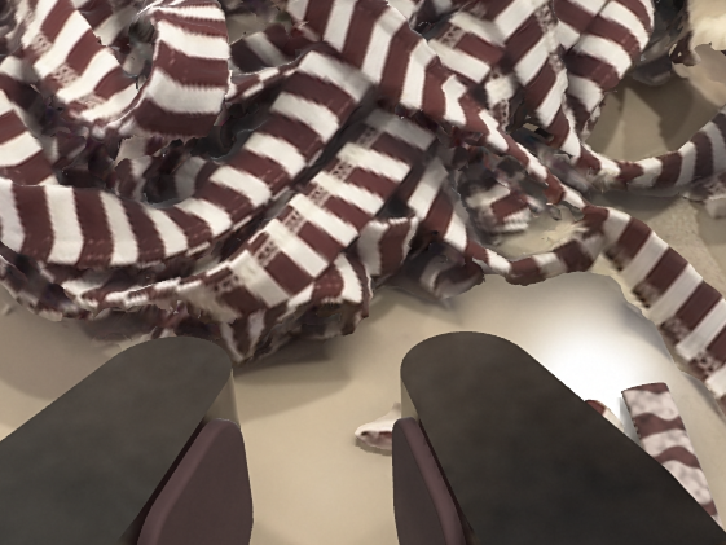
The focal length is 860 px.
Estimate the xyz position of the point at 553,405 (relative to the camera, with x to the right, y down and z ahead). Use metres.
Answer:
(0.027, 0.019, 0.123)

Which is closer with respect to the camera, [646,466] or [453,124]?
[646,466]

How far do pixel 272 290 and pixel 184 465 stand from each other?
7.8cm

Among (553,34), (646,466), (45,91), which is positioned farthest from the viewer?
(553,34)

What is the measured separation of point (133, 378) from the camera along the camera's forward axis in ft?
0.437

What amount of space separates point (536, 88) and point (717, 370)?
8.3 centimetres

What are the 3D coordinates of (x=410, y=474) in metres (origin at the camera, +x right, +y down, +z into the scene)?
(0.007, 0.029, 0.122)

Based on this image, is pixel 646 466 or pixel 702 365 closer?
pixel 646 466

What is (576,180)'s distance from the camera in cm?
24.1

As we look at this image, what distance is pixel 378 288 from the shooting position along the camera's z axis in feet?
0.746

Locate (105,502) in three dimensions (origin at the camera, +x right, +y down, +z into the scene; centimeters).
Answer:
(-3.3, 2.9, 11.1)

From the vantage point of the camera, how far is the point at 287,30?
22.3cm

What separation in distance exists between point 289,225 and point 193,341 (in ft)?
0.191

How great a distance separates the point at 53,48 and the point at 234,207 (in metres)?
0.055

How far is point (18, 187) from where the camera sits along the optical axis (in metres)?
0.183

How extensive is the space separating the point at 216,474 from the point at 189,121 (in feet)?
0.268

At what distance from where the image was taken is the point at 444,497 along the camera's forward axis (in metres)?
0.111

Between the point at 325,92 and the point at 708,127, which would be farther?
the point at 708,127

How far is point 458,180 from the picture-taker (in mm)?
237

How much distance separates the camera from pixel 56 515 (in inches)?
4.29

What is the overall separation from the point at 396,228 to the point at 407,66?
3.9 cm

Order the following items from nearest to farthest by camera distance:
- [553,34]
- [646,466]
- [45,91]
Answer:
[646,466] → [45,91] → [553,34]

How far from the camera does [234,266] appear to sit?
0.183 m
